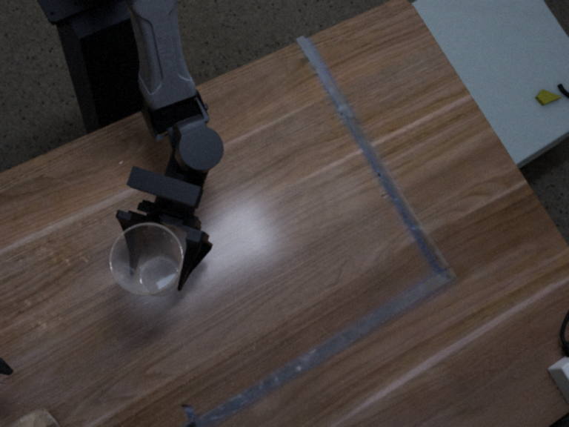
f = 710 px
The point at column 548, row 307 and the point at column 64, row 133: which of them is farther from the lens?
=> The point at column 64, row 133.
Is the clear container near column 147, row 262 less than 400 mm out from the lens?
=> No.
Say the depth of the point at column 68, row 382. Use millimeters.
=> 988 mm.
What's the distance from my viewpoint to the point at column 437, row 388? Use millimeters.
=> 1067 mm.
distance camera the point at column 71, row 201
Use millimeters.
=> 1060 mm.
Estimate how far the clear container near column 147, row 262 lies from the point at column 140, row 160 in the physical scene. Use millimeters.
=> 169 mm.
